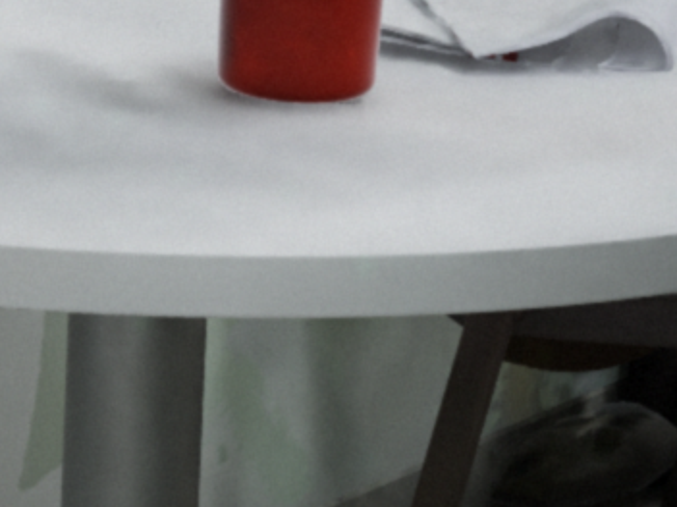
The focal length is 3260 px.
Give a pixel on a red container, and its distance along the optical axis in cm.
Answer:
[319,51], 155.9 cm

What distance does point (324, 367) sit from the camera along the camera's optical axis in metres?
2.81

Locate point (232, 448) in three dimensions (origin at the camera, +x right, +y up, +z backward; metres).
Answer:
(-0.089, -0.163, -2.726)

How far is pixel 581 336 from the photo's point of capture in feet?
8.33

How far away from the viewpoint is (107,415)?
5.853ft

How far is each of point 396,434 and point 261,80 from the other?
54.48 inches

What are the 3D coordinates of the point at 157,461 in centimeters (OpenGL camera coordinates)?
(-10.0, -11.4, -179.3)

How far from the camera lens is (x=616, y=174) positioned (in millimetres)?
1478

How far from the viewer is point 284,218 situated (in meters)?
1.38

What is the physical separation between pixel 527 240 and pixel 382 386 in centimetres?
153.1

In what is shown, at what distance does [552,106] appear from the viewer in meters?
1.60

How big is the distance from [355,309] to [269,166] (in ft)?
0.46

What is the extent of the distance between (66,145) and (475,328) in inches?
43.14

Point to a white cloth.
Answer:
(512, 24)

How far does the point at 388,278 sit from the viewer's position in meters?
1.34

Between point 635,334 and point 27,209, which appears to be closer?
point 27,209

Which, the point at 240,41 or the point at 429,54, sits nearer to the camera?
the point at 240,41

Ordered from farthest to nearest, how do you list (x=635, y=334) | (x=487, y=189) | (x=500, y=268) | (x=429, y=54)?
1. (x=635, y=334)
2. (x=429, y=54)
3. (x=487, y=189)
4. (x=500, y=268)

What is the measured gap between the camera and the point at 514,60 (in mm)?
1674
